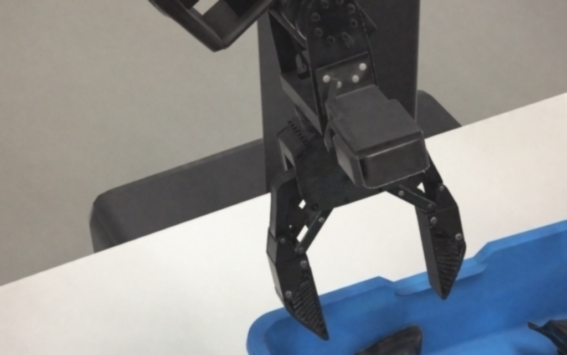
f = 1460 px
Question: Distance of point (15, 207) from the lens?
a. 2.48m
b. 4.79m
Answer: a. 2.48m

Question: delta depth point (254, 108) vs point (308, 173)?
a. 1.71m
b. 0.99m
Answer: a. 1.71m

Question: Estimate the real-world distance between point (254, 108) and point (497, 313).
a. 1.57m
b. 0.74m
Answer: a. 1.57m

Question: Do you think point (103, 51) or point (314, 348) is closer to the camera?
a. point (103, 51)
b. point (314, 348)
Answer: b. point (314, 348)

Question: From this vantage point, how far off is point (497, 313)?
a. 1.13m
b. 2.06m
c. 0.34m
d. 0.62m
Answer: a. 1.13m

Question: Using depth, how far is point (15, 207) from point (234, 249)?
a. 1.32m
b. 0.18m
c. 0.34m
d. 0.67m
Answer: a. 1.32m

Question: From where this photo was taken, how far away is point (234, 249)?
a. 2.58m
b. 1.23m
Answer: b. 1.23m

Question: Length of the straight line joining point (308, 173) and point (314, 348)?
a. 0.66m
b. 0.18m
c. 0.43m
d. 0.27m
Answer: b. 0.18m

